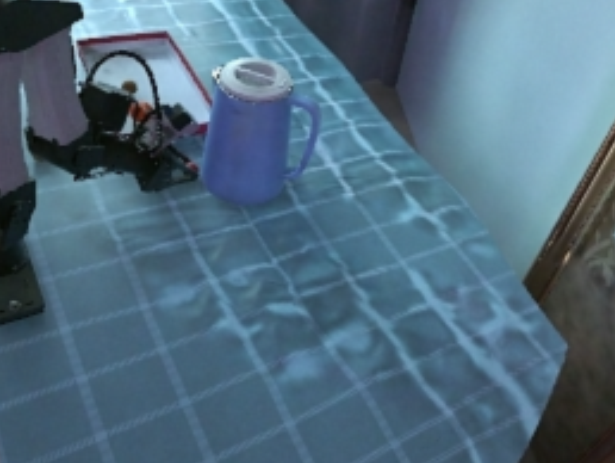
Prompt: how far apart the light blue pitcher at (253, 113) and the surface at (466, 5)
No need to be exact. Reply in plain English.
Response: About 4 feet.

Prompt: Depth to the light blue pitcher at (253, 113), please. No need to be exact. Reply in plain English.
Response: That's 3 feet.

Prompt: How far is the surface at (604, 211) located from the surface at (408, 89)? No need to be exact. Reply in plain English.
Response: About 4 feet, straight-line.

Prompt: Is the surface at (408, 89) at less than 3.7 feet from the camera? True or false?
Response: false

